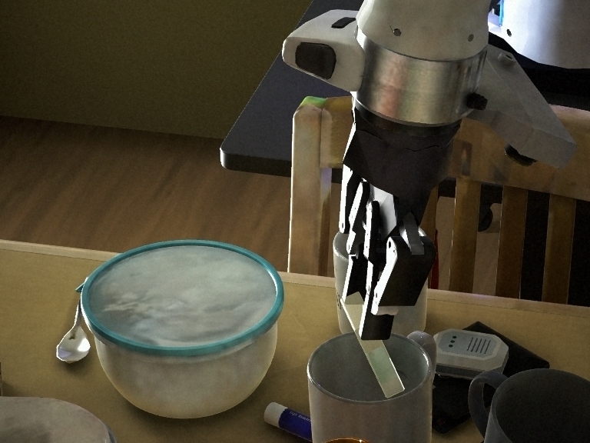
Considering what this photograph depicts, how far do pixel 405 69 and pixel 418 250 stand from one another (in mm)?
124

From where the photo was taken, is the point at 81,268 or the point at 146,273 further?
the point at 81,268

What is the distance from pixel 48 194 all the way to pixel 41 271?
159.7cm

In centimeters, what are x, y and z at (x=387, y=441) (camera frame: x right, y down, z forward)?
(6.5, 15.5, 153.2)

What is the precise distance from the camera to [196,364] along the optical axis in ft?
5.412

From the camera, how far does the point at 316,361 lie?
156.8 cm

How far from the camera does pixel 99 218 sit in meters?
3.406

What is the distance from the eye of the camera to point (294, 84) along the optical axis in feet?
7.020

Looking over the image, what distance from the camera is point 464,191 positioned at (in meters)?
1.911

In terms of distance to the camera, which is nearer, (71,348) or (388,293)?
(388,293)

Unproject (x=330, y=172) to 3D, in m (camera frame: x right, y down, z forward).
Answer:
(0.032, -0.044, 1.951)

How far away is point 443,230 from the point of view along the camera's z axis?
3.339m

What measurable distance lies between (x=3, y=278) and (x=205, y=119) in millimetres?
1595

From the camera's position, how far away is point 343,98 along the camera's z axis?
1.916 meters

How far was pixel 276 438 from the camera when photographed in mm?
1678

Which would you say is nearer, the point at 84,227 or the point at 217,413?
the point at 217,413

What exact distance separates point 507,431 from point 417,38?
303 mm
